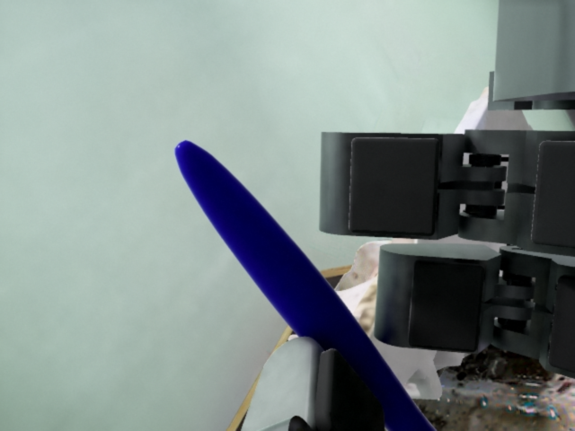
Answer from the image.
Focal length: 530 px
measured distance the spot at pixel column 552, row 142 to the blue toothbrush at column 216, row 197: 0.068 m
lens-to-blue toothbrush at column 216, row 197 distance: 0.112 m
depth to the spot at pixel column 489, row 123: 0.466 m
the spot at pixel column 304, row 353 camera range: 0.115 m
the spot at pixel column 263, row 267 ↔ the spot at pixel column 304, row 353 distance: 0.021 m
depth of the spot at pixel column 242, row 254: 0.116 m
3D dist the spot at pixel column 489, row 123 to the spot at pixel column 425, row 287: 0.387 m
